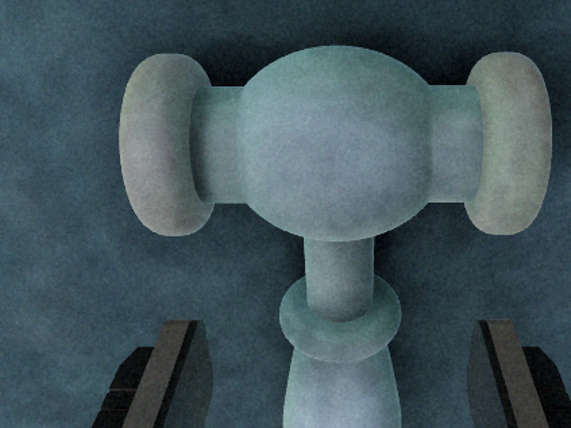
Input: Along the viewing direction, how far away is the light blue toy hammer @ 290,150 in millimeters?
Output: Approximately 98 mm.
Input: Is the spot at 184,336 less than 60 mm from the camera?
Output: No.
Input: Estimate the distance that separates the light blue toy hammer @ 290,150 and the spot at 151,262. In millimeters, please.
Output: That's roughly 72 mm.
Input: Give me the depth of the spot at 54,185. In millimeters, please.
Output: Close to 147 mm.
